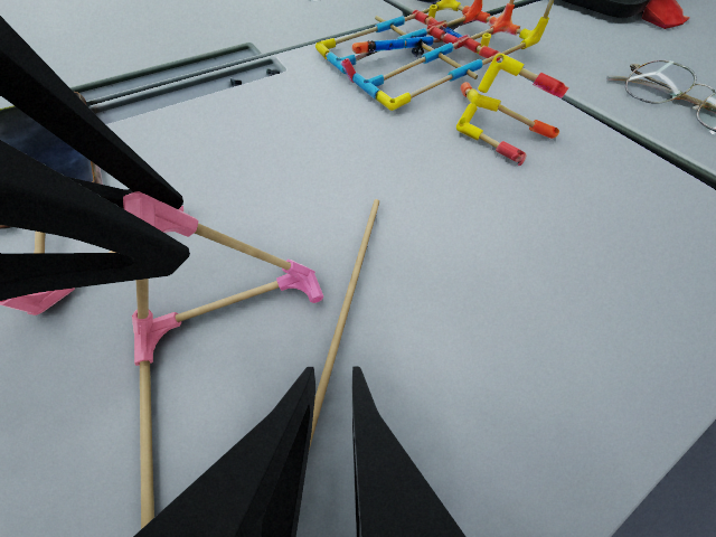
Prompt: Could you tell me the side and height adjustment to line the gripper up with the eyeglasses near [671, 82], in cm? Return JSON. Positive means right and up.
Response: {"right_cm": 33.0, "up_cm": 14.2}

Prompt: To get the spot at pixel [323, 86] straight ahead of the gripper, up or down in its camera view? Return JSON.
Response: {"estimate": "up"}

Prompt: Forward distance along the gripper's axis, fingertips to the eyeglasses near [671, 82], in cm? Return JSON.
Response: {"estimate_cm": 24.8}

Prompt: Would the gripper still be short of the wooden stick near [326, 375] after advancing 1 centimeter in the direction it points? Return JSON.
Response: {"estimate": true}

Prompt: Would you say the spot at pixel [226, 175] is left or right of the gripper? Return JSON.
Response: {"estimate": "left"}

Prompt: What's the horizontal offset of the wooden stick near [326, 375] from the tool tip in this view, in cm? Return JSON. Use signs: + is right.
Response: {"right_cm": -0.7}

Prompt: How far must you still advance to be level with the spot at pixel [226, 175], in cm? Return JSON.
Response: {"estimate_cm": 16.1}

